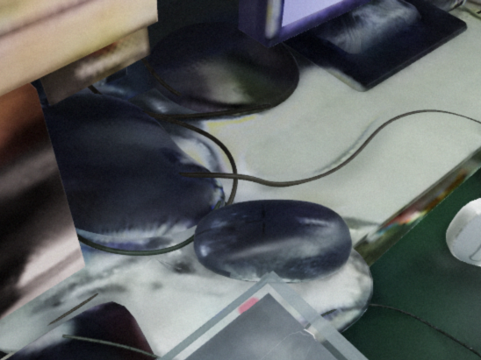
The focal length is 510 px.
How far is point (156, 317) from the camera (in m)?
0.344
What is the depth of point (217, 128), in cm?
47.3
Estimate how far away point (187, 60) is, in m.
0.518
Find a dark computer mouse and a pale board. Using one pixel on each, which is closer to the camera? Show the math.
Dark computer mouse: at (297, 228), depth: about 35.7 cm
Pale board: at (326, 117), depth: about 49.9 cm
Depths: 35.7 < 49.9
Closer to the camera: dark computer mouse
